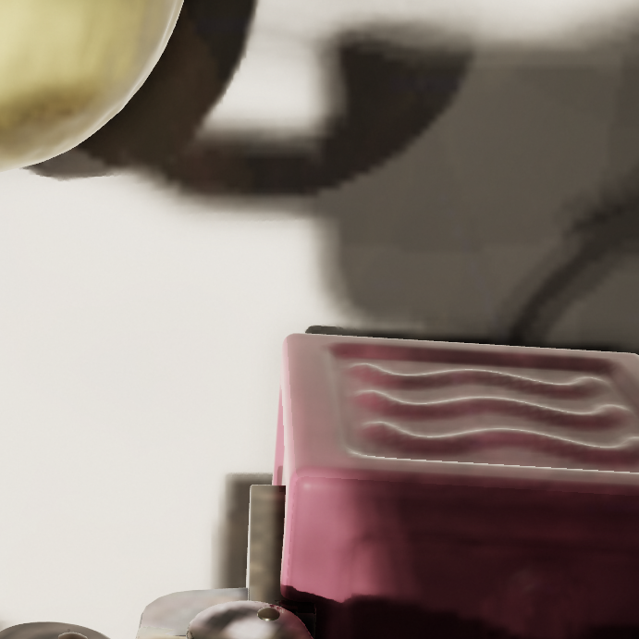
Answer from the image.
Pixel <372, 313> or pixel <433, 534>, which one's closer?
Pretty sure it's pixel <433, 534>.
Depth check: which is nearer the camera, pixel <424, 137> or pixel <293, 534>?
Should be pixel <293, 534>.
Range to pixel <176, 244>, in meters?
Roughly 0.180 m from the viewpoint.
